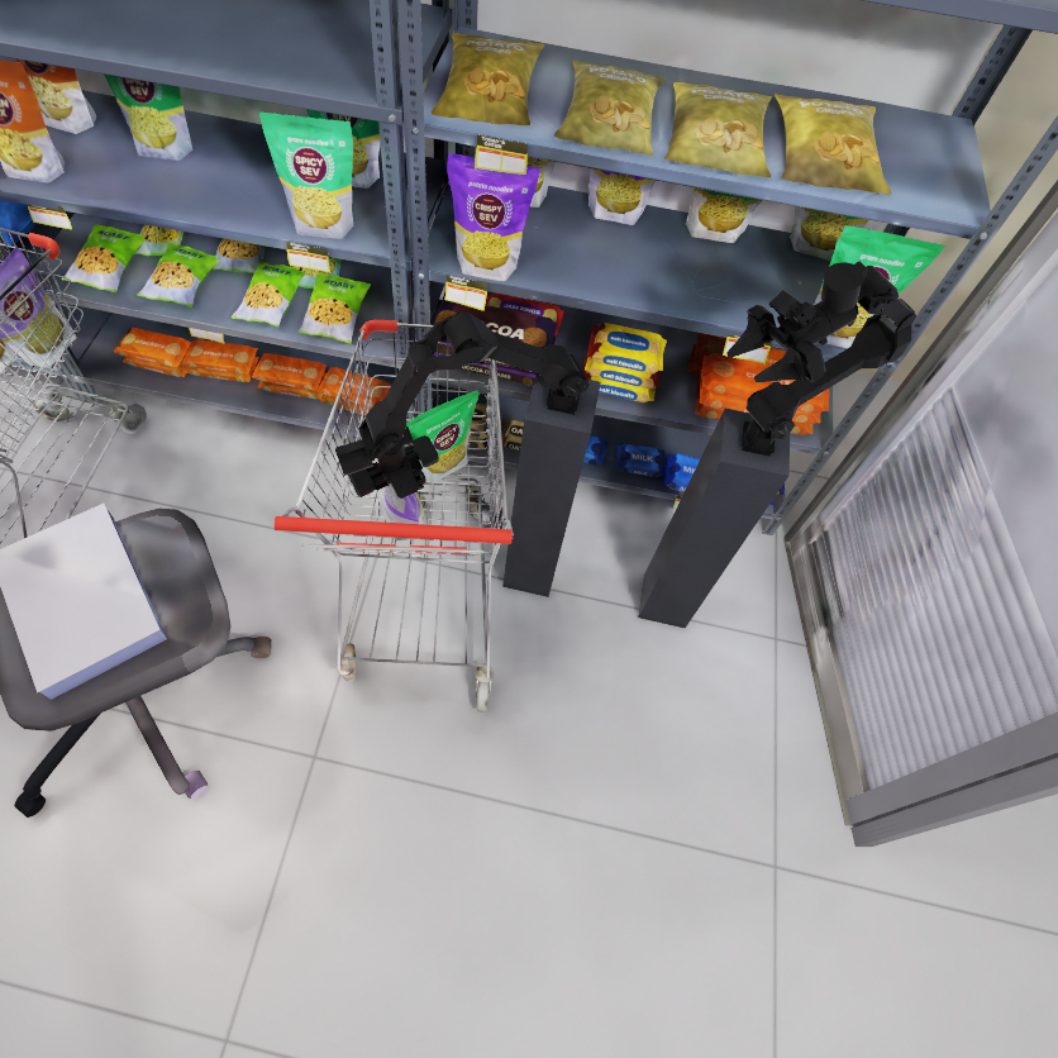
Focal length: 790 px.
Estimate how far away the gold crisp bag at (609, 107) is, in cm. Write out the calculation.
True size ≈ 16.1 cm
Opposite edges: (572, 101), (651, 114)
Size in the image = √((651 − 572)² + (114 − 101)²) = 80 px
Depth = focal length × true size / size in the image = 790 × 16.1 / 80 = 159.0 cm
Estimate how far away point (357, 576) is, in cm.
235.2
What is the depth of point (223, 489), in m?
2.484
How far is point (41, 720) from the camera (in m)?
1.619
